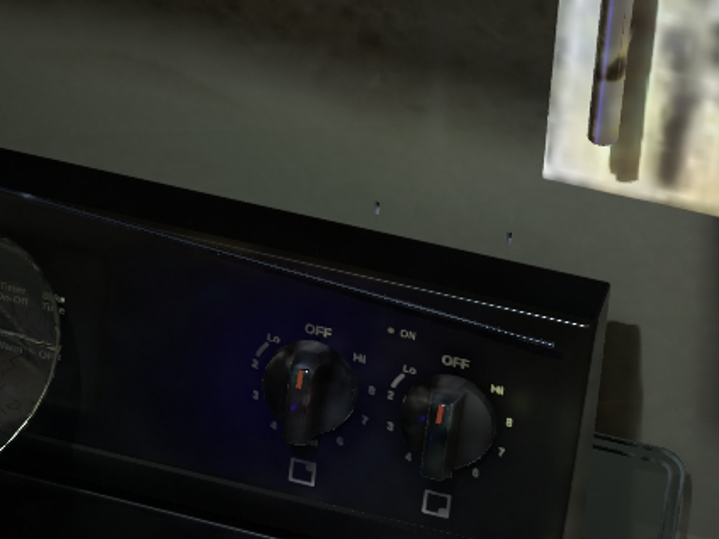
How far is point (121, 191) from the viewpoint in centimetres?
167.7

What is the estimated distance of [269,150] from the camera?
173.6cm

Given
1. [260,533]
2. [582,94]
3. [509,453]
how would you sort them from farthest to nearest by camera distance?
1. [260,533]
2. [509,453]
3. [582,94]

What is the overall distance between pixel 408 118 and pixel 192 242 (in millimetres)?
137

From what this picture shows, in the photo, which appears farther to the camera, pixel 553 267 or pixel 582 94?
pixel 553 267

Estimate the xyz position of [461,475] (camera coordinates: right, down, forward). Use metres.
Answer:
(0.053, 0.106, 1.666)

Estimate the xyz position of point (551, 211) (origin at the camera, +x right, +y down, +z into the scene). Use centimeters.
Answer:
(10.1, -3.0, 170.5)

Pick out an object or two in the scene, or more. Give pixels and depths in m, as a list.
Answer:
- stove knob (325, 402): 1.659 m

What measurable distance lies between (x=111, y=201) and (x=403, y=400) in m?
0.18

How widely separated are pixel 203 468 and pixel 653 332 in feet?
0.83

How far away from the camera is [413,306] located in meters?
1.61

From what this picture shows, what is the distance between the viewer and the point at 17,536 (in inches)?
71.61

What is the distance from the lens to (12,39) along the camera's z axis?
1.74 metres

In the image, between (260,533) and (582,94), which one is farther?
(260,533)

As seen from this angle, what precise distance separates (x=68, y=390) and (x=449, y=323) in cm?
21.9

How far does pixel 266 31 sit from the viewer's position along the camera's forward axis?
1684 millimetres

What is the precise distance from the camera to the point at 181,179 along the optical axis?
176.9cm

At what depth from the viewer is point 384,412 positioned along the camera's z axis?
5.454 feet
